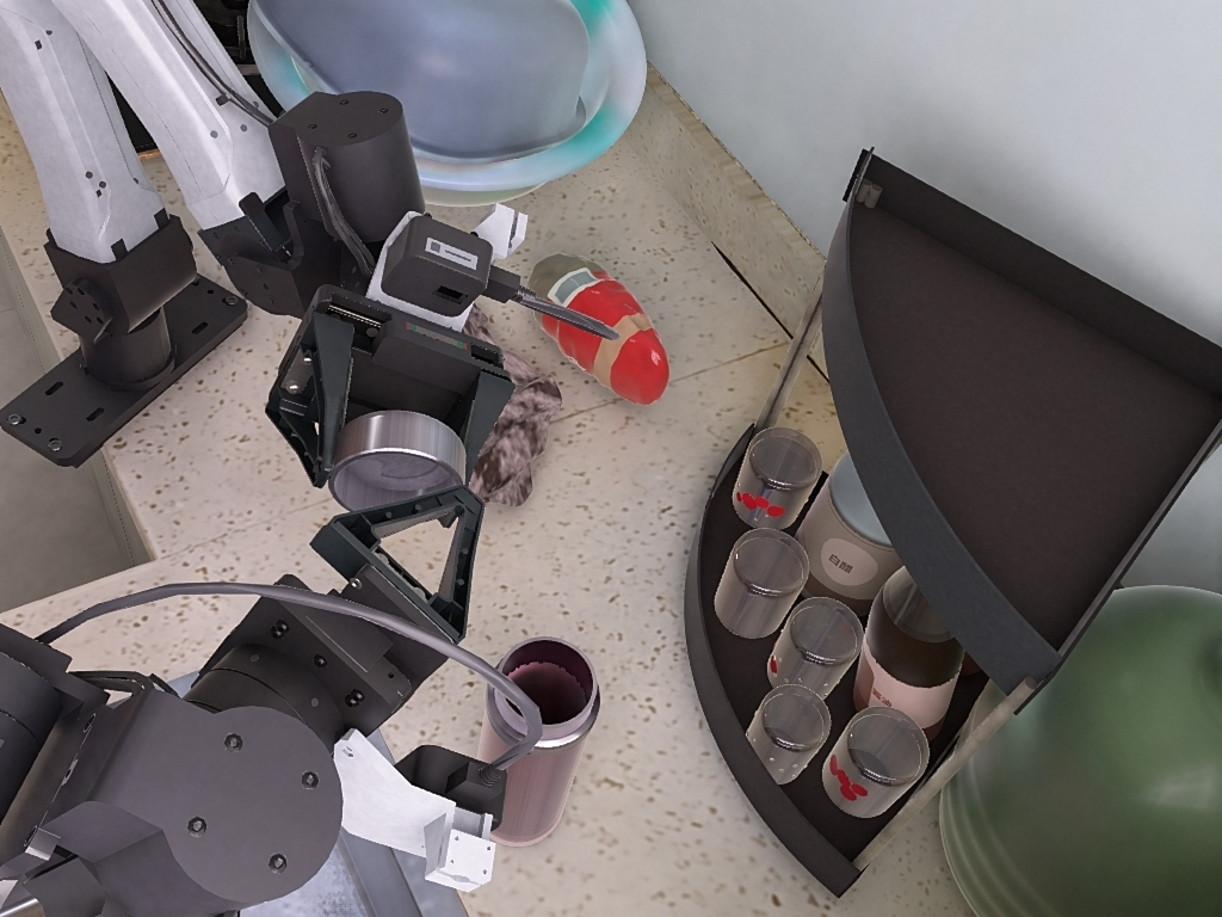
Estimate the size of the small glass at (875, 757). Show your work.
True size ≈ 7.8 cm
Edges: (832, 801), (913, 720)
Apparent size = √((913 − 832)² + (801 − 720)²) = 115 px
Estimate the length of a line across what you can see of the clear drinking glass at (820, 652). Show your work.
True size ≈ 5.0 cm
Edges: (781, 631), (848, 667)
Apparent size = √((848 − 781)² + (667 − 631)²) = 76 px
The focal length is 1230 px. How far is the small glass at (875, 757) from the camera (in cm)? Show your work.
Depth = focal length × true size ÷ apparent size = 1230 × 7.8 ÷ 115 = 83.4 cm
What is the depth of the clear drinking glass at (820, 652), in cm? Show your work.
Depth = focal length × true size ÷ apparent size = 1230 × 5.0 ÷ 76 = 80.9 cm
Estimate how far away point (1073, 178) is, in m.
0.791
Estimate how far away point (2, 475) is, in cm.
177.3
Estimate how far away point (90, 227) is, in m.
0.788
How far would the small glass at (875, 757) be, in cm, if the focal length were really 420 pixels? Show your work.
Depth = focal length × true size ÷ apparent size = 420 × 7.8 ÷ 115 = 28.5 cm
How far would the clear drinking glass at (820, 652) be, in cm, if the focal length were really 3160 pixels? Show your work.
Depth = focal length × true size ÷ apparent size = 3160 × 5.0 ÷ 76 = 207.9 cm
